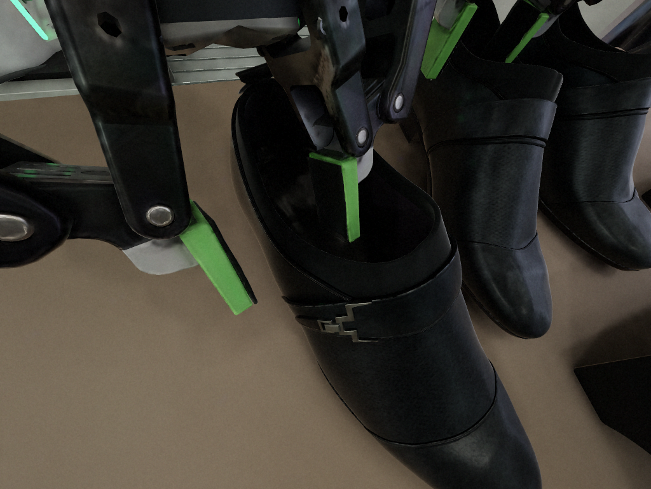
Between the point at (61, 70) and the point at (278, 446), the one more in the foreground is the point at (278, 446).
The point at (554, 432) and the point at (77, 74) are 11.8 in apart.
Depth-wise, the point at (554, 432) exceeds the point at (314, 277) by 2.8 in.
